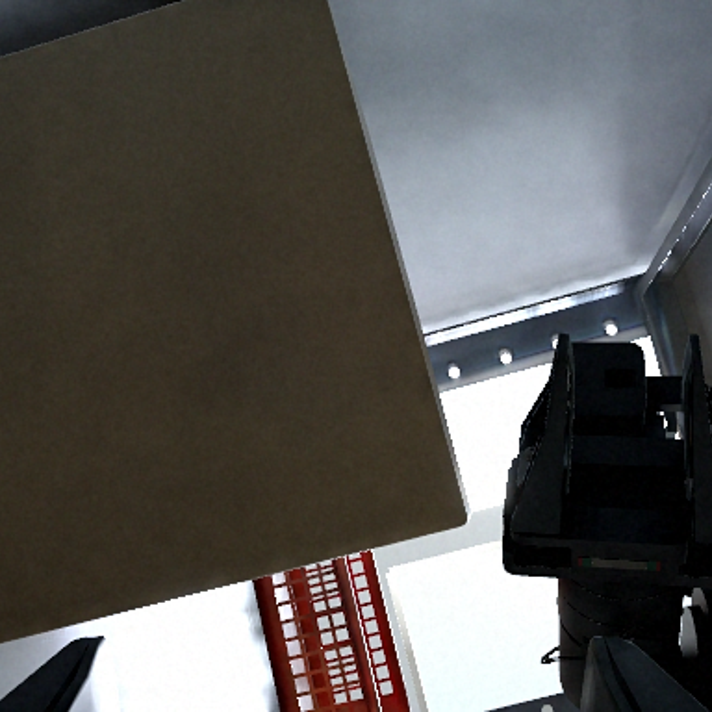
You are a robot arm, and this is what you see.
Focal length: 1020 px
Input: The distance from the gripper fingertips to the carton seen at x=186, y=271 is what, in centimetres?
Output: 24.6
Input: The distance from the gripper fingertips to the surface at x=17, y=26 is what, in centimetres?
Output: 32.8
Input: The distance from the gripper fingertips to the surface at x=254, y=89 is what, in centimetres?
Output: 26.9
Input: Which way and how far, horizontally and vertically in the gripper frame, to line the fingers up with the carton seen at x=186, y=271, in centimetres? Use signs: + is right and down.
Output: -5.3, 5.0
